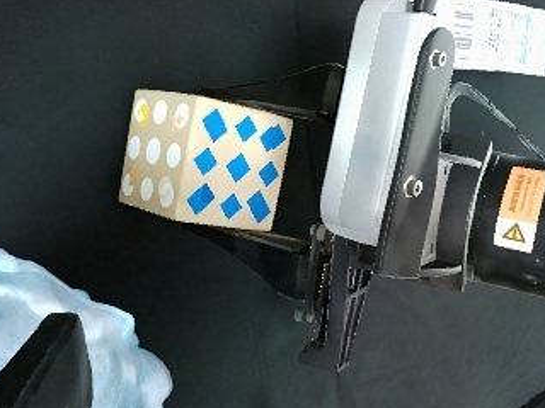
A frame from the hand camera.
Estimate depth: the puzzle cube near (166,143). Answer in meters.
0.347
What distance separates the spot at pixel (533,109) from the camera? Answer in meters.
0.591
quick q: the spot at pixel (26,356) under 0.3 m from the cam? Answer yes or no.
yes
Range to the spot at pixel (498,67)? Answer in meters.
0.449
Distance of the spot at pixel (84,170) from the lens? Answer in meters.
0.366
